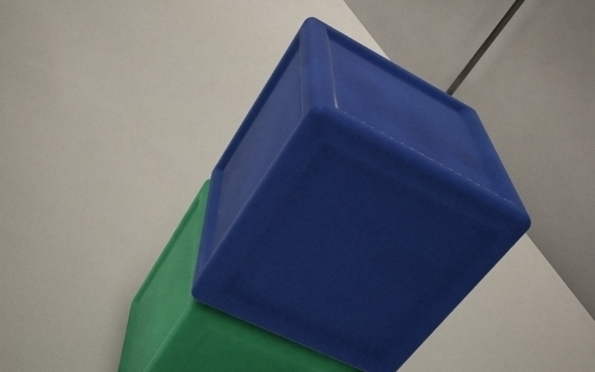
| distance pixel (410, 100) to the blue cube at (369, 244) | 4 cm |
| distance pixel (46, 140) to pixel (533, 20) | 36 cm |
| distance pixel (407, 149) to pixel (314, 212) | 2 cm |
